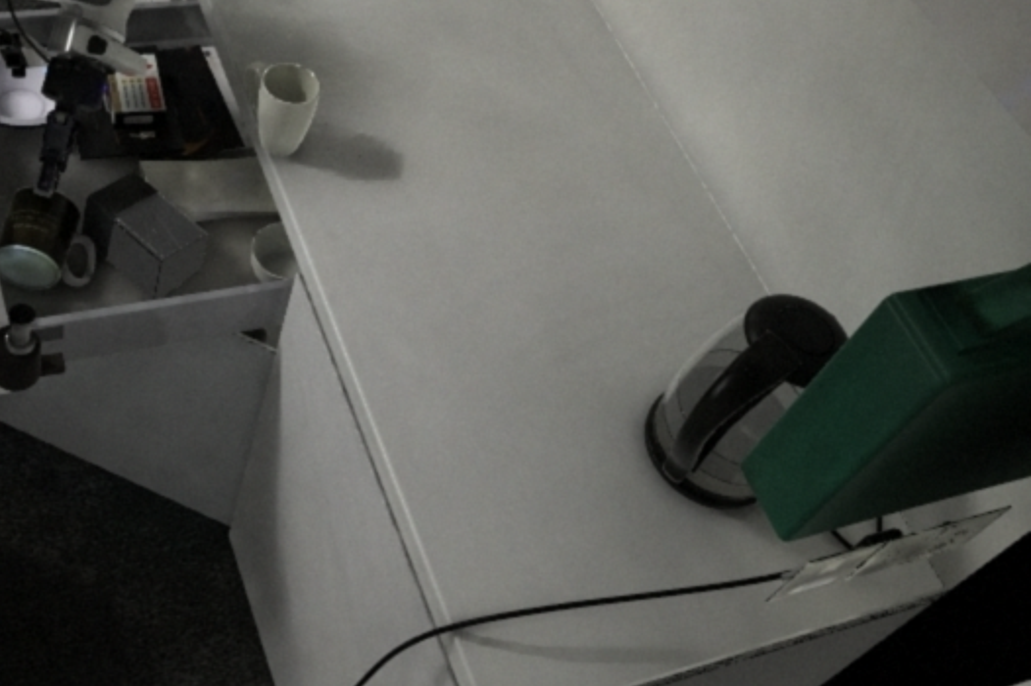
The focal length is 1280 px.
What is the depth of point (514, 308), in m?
1.534
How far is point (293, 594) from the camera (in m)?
1.816
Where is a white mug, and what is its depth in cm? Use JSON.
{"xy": [285, 110], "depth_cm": 151.1}
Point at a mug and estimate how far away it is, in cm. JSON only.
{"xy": [30, 228], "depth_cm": 158.0}
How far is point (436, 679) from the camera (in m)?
1.345
